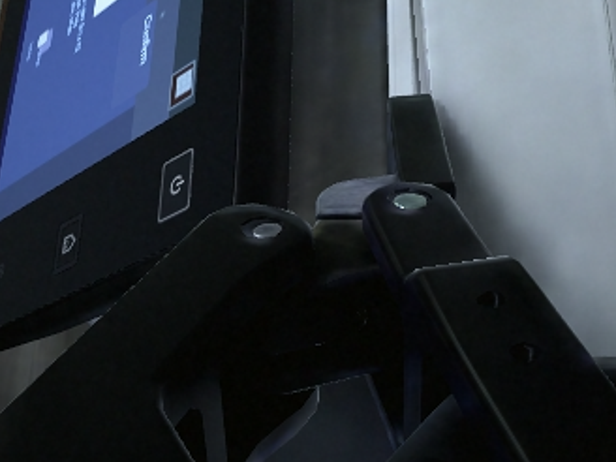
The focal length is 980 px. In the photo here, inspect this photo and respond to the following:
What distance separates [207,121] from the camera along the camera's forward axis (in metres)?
0.28

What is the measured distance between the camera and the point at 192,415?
4.12 inches

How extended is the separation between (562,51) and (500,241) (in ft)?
0.12

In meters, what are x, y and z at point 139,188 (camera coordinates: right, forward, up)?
(-0.050, 0.295, 0.013)

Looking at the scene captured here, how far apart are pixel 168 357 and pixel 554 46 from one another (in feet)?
0.32

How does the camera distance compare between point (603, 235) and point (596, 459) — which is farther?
point (603, 235)

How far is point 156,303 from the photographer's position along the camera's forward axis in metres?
0.10

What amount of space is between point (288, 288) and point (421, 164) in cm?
3.4

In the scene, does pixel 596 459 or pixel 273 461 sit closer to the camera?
pixel 596 459

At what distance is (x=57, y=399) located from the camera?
0.300ft

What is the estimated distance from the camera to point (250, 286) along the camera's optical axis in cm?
11.0

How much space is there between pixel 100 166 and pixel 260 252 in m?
0.21

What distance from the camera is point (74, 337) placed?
1.43m

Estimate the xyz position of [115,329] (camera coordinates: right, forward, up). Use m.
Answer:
(-0.020, 0.101, -0.010)

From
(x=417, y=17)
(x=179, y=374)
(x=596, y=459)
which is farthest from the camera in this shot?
(x=417, y=17)

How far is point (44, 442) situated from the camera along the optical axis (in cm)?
8.7

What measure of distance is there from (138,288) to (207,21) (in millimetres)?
202

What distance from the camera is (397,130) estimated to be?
15.1cm

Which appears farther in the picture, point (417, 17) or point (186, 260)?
point (417, 17)

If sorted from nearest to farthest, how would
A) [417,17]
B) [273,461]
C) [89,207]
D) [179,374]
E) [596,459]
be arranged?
[596,459] < [179,374] < [417,17] < [89,207] < [273,461]

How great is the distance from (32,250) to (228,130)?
10.2 cm

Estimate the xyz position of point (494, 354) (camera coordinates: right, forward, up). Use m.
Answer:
(0.017, 0.088, -0.011)

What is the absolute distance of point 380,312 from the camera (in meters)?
0.12
